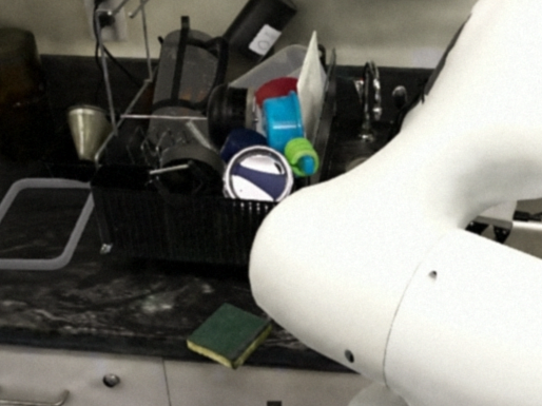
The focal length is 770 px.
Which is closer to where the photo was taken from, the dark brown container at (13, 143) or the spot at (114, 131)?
The spot at (114, 131).
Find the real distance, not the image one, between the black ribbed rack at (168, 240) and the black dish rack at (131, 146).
0.214 metres.
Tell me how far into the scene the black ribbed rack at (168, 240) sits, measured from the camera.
1.009 metres.
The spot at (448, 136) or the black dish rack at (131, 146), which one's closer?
The spot at (448, 136).
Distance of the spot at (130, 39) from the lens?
1.426 metres.
